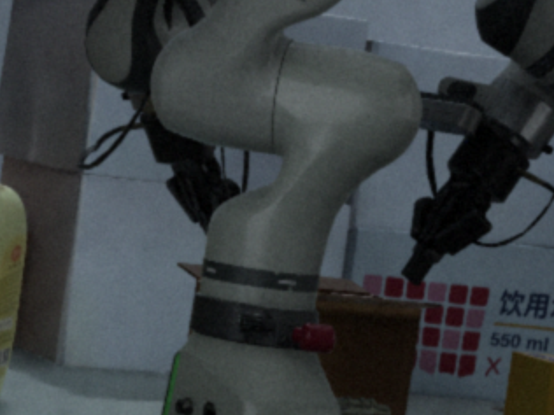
Which is nearer in depth, the surface at (x=330, y=56) or the surface at (x=505, y=214)?
Measured from the camera, the closer of the surface at (x=330, y=56) and the surface at (x=505, y=214) is the surface at (x=330, y=56).

depth of the surface at (x=297, y=265)
The estimated depth of the surface at (x=297, y=265) from the camera is 2.88 m.

Camera-to-yellow product carton located at (x=546, y=403) range?
The range from the camera to the yellow product carton located at (x=546, y=403) is 3.44 m.

I want to know how far the surface at (x=370, y=274) is from the camera.
The surface at (x=370, y=274) is at a depth of 3.68 m.

